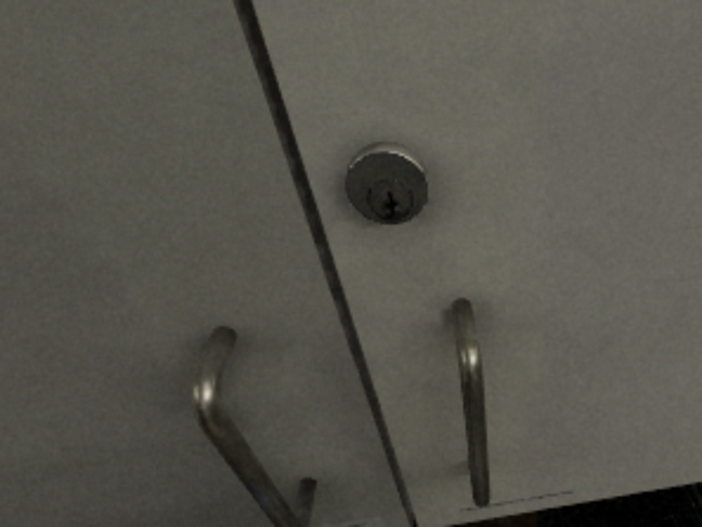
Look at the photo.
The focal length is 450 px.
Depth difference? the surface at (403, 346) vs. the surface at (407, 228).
Around 0.031 m
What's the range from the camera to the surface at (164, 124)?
Around 0.134 m
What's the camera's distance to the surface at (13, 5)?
Around 0.124 m
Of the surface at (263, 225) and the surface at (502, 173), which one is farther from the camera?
The surface at (263, 225)
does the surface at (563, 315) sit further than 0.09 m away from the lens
Yes
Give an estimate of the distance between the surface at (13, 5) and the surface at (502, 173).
Around 0.110 m
